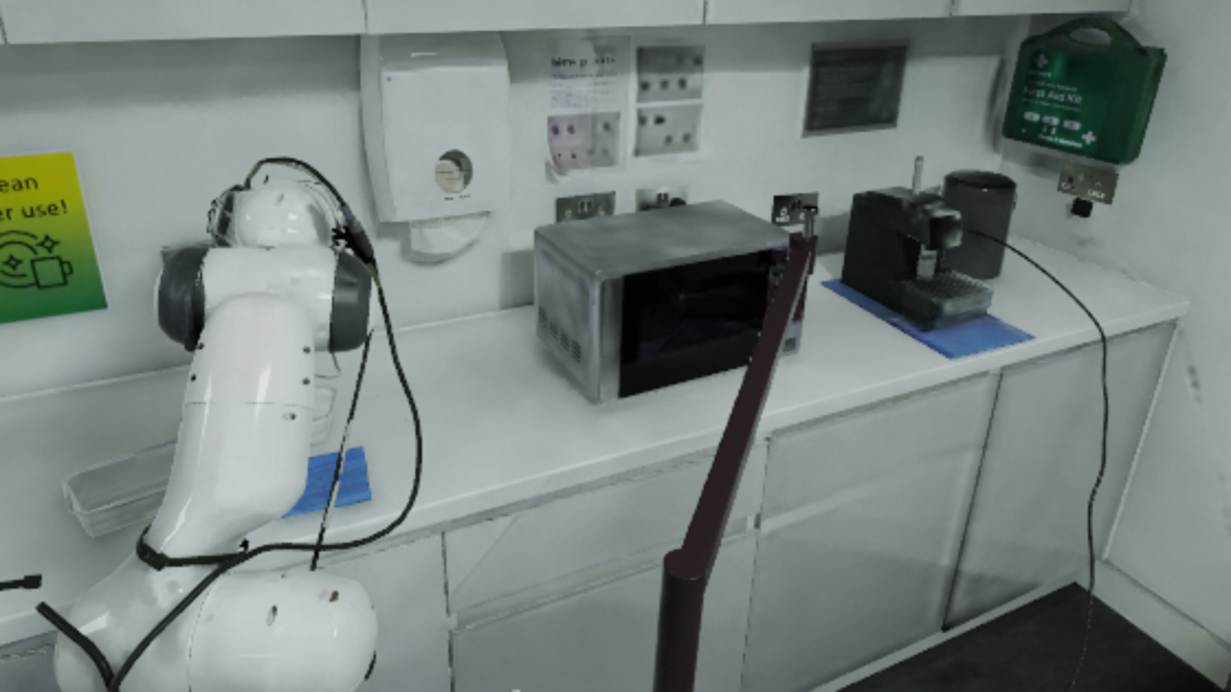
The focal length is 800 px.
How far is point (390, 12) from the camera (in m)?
1.198
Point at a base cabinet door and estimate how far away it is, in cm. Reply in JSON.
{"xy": [840, 539], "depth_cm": 164.6}
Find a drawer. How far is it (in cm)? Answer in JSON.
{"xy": [579, 545], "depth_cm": 133.1}
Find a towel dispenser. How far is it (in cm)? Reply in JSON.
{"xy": [409, 108], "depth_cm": 141.3}
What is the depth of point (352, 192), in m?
1.551
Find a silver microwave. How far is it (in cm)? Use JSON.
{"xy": [651, 275], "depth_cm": 136.2}
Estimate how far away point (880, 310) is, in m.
1.818
